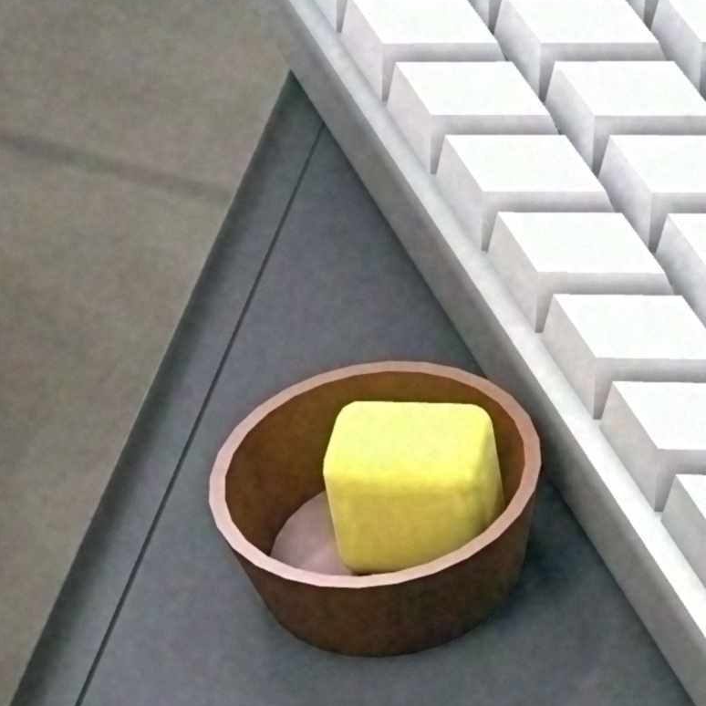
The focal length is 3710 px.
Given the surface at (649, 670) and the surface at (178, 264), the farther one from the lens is the surface at (178, 264).
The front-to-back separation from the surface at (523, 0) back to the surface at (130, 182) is 878 millimeters.
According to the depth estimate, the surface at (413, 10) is 520 millimeters from the camera.
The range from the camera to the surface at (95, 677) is 466 millimeters.
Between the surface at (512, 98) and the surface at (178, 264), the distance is 857 millimeters.
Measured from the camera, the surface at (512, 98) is 501 millimeters away.
